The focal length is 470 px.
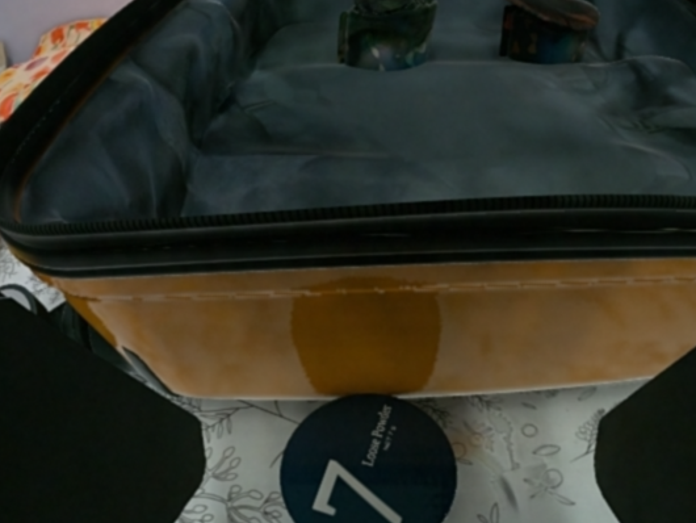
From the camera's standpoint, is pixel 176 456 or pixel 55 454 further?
pixel 176 456

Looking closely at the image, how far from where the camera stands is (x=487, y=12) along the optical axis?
0.405m

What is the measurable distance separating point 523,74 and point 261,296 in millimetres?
299

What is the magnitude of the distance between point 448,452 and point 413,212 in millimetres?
94

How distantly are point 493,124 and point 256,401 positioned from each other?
0.215m

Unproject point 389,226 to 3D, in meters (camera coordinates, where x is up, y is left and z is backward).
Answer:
(0.007, -0.008, -0.095)

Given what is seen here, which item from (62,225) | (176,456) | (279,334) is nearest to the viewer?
(176,456)

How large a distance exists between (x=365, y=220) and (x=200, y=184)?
0.189 m

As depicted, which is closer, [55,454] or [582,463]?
[55,454]

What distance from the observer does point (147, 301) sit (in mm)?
123

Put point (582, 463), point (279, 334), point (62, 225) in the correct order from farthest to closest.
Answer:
point (582, 463) → point (279, 334) → point (62, 225)

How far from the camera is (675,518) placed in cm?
4.5

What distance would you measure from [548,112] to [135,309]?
10.93 inches

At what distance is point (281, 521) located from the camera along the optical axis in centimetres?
16.0

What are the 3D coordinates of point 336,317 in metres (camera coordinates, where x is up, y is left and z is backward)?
(-0.015, 0.003, -0.126)

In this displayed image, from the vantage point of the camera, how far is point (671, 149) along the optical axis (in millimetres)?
246

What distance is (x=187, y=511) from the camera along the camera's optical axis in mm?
164

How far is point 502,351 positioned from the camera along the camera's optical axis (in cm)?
14.0

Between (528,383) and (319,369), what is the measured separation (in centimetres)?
7.5

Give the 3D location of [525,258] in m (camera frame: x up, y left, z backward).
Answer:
(0.001, -0.039, -0.100)

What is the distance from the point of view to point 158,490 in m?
0.066

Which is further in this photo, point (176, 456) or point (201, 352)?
point (201, 352)

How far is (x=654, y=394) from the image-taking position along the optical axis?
55 mm
